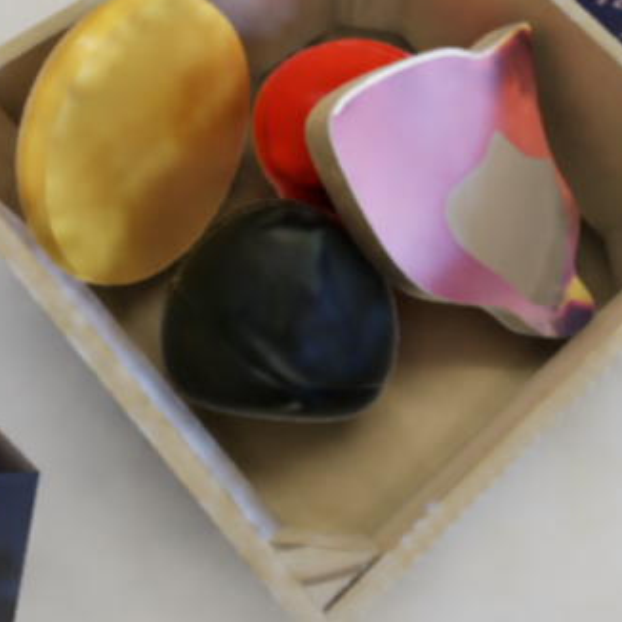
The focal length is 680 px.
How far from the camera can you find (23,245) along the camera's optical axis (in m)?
0.136

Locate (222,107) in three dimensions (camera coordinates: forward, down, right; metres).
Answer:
(0.176, -0.052, -0.022)

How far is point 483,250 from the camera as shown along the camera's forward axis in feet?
0.523

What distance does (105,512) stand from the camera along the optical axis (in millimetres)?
184

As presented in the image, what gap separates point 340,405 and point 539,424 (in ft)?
0.149

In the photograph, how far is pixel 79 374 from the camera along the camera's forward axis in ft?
0.632

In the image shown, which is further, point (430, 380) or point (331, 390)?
point (430, 380)

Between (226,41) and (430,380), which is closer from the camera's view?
(226,41)

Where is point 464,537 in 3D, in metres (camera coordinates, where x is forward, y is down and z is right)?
(0.179, 0.059, 0.041)

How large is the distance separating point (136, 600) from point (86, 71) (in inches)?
4.89

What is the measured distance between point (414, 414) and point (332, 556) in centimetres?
6.9

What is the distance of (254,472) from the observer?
18.2cm

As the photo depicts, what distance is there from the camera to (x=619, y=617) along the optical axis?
17.3cm

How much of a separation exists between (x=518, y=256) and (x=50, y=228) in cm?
10.5

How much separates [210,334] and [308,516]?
0.060m

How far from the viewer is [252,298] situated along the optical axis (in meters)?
0.144

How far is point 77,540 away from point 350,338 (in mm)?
90

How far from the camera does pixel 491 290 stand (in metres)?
0.162

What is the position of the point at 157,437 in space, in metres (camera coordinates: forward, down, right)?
(0.127, 0.022, -0.026)

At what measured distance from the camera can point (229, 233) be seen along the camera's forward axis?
0.493 ft
